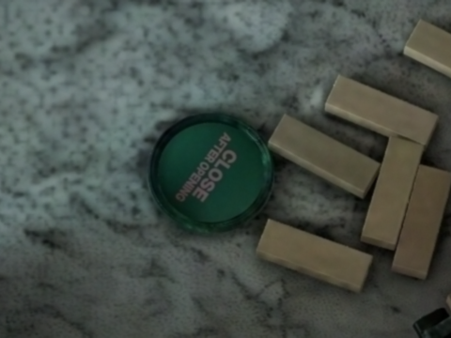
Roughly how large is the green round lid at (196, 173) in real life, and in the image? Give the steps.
Real size ~ 8.7 cm
Edge pixels: (147, 173), (274, 173)
Apparent size = 274 - 147 = 127 px
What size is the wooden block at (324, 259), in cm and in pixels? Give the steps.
Real size ~ 7.6 cm
Edge pixels: (261, 237), (367, 274)
Apparent size = sqrt((367 - 261)**2 + (274 - 237)**2) = 112 px
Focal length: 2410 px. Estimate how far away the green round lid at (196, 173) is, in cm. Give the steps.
Depth = focal length * real size / apparent size = 2410 * 8.7 / 127 = 165.1 cm
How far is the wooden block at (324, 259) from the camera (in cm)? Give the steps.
Depth = focal length * real size / apparent size = 2410 * 7.6 / 112 = 163.5 cm
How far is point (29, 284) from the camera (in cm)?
162.6
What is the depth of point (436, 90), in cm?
167.9
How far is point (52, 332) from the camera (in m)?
1.61
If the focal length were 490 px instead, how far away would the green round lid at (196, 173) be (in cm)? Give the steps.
Depth = focal length * real size / apparent size = 490 * 8.7 / 127 = 33.6 cm
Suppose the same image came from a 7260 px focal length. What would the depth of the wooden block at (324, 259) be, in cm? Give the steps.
Depth = focal length * real size / apparent size = 7260 * 7.6 / 112 = 492.6 cm
